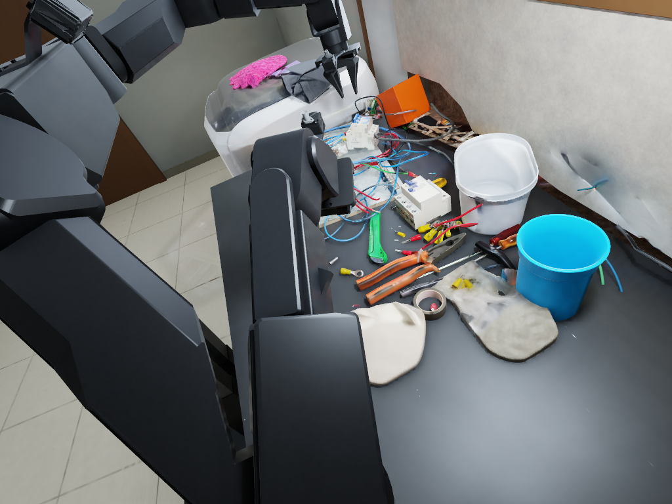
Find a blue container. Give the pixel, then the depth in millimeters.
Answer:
[556, 279], 441 millimeters

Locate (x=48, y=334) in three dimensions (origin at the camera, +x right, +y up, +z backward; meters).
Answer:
(-0.197, -0.056, -0.238)

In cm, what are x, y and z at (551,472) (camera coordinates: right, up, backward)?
(24.7, -25.3, -39.9)

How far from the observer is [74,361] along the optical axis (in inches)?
9.11

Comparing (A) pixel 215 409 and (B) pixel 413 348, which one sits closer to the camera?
(A) pixel 215 409

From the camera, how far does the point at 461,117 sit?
98.3 centimetres

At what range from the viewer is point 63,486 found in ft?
4.668

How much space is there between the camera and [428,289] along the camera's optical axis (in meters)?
0.589

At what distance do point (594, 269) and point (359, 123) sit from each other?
66.0 centimetres

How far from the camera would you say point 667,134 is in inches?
16.73

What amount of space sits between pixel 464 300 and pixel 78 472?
1.767 m

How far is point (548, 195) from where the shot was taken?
0.683 metres

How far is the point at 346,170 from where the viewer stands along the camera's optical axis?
45.3cm

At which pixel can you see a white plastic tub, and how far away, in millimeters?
(505, 170), 713 millimeters

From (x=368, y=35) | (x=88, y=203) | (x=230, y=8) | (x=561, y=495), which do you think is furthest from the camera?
(x=368, y=35)

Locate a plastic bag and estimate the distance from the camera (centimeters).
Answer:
[516,327], 49.5 centimeters

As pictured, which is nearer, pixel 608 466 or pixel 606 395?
pixel 608 466

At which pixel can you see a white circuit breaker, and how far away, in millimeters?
(419, 207), 682 millimeters

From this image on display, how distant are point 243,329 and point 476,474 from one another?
43.8cm

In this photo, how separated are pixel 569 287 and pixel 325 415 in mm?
383

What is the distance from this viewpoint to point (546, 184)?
72.5 cm

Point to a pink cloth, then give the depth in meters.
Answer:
[251, 75], 1.138 meters
